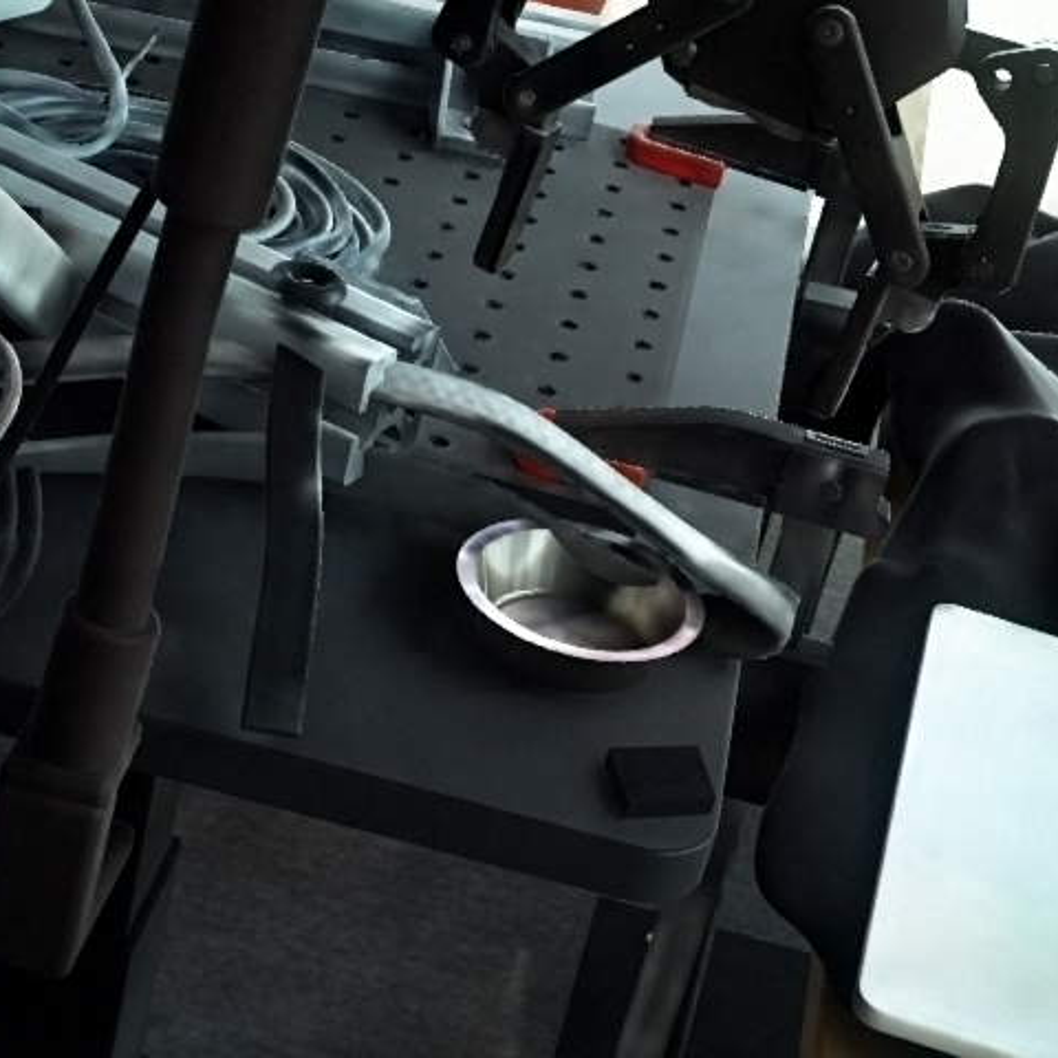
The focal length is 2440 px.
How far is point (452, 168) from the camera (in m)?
0.894
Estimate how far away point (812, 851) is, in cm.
65.3
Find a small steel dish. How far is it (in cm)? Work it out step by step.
Location: (556, 646)
Edge pixels: (458, 578), (693, 637)
Size in the image = √((693 - 458)² + (637 - 578)²) = 242 px
Actual size ≈ 6.4 cm
Depth = focal length × actual size / size in the image = 2440 × 6.4 / 242 = 64.5 cm
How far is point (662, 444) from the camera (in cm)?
71.2
